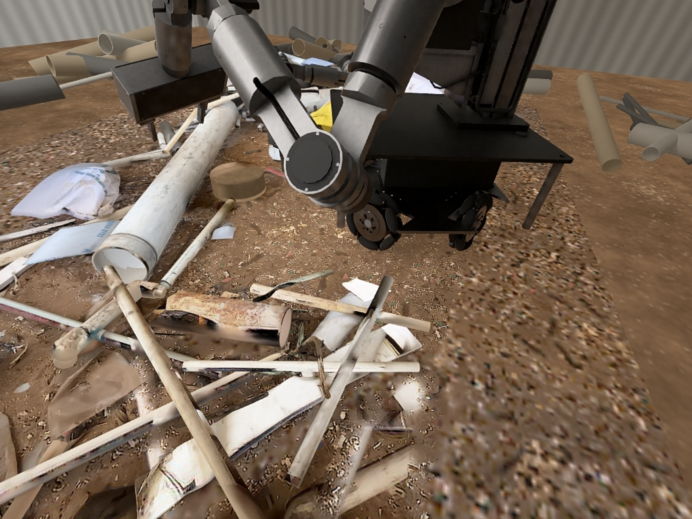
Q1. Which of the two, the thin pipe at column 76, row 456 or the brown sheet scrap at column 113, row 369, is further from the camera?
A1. brown sheet scrap

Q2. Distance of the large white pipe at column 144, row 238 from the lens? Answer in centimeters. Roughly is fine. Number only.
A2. 76

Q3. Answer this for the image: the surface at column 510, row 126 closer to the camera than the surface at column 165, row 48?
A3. no

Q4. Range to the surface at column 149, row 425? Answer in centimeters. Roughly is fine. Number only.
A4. 51

